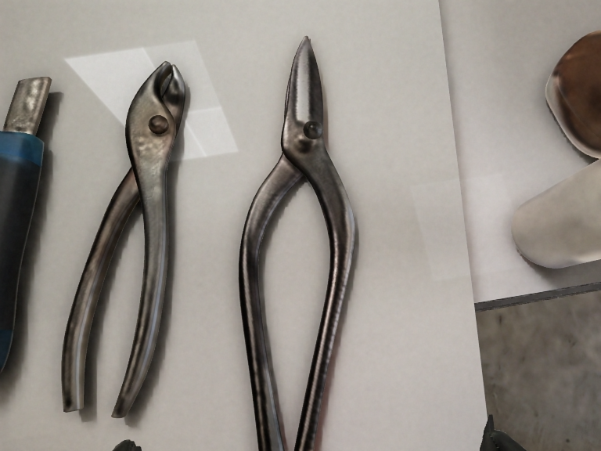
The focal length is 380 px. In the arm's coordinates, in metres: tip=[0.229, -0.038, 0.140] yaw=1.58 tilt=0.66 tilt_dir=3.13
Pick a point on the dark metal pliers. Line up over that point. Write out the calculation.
Dark metal pliers: at (162, 127)
Going straight down, the gripper lands at: (308, 388)
Error right in the picture ≈ -0.083 m
Error up in the picture ≈ 0.144 m
Picture right, in the arm's axes = (cos(yaw), sin(yaw)) = (cos(1.58), sin(1.58)) = (-0.009, 1.000)
Picture up, in the arm's axes = (-sin(yaw), cos(yaw)) = (-1.000, -0.009)
Move = error right × picture right + error up × picture up = -0.083 × (-0.009, 1.000) + 0.144 × (-1.000, -0.009) = (-0.143, -0.084) m
Goal = tip + move = (0.229, -0.038) + (-0.143, -0.084) = (0.086, -0.122) m
Length of the move = √((-0.143)² + (-0.084)²) = 0.166 m
Already lined up (within 0.02 m)? 0.166 ≥ 0.02, so no
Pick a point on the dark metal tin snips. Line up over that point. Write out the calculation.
Dark metal tin snips: at (309, 164)
Going straight down, the gripper lands at: (308, 388)
Error right in the picture ≈ 0.003 m
Error up in the picture ≈ 0.121 m
Picture right, in the arm's axes = (cos(yaw), sin(yaw)) = (cos(1.58), sin(1.58)) = (-0.009, 1.000)
Picture up, in the arm's axes = (-sin(yaw), cos(yaw)) = (-1.000, -0.009)
Move = error right × picture right + error up × picture up = 0.003 × (-0.009, 1.000) + 0.121 × (-1.000, -0.009) = (-0.121, 0.002) m
Goal = tip + move = (0.229, -0.038) + (-0.121, 0.002) = (0.108, -0.036) m
Length of the move = √((-0.121)² + 0.002²) = 0.121 m
Already lined up (within 0.02 m)? 0.121 ≥ 0.02, so no
